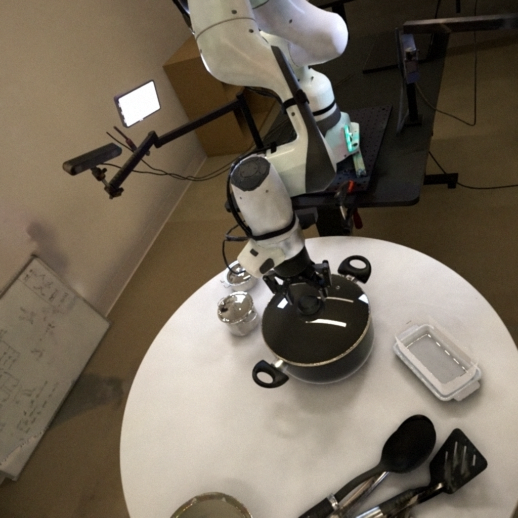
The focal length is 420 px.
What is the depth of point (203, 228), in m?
2.759
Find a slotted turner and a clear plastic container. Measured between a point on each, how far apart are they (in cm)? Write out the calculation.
Slotted turner: pixel (470, 470), depth ≈ 68.0 cm
Clear plastic container: pixel (416, 334), depth ≈ 90.9 cm
Difference across the image ≈ 17.9 cm
Depth difference = 90.9 - 68.0 = 22.9 cm
Total distance = √(difference across the image² + depth difference²) = √(17.9² + 22.9²) = 29.1 cm
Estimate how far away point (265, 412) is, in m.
0.928
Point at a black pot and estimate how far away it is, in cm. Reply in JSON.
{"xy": [337, 369], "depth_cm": 85.8}
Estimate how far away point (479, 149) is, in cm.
237.1
